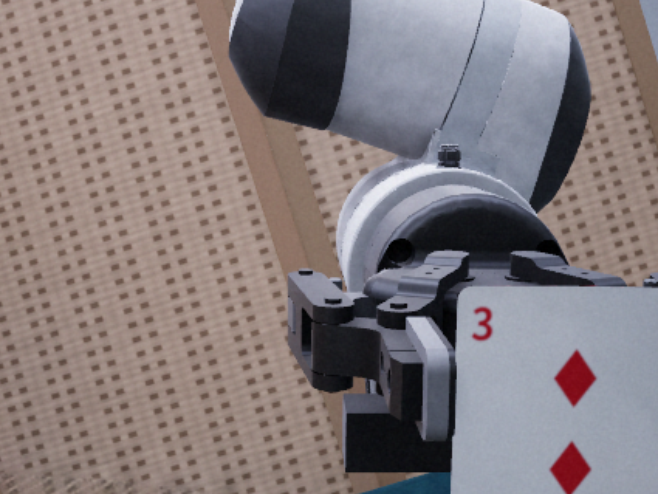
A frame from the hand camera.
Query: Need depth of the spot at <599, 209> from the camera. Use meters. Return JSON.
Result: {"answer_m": 1.124}
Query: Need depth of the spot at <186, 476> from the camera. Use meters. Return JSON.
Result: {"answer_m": 1.115}
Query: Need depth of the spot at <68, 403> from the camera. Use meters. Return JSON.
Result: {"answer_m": 1.120}
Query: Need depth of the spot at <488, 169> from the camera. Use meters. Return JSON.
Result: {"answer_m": 0.422}
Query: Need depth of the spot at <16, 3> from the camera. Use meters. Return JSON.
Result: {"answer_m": 1.098}
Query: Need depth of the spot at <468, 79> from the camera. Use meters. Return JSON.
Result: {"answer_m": 0.408}
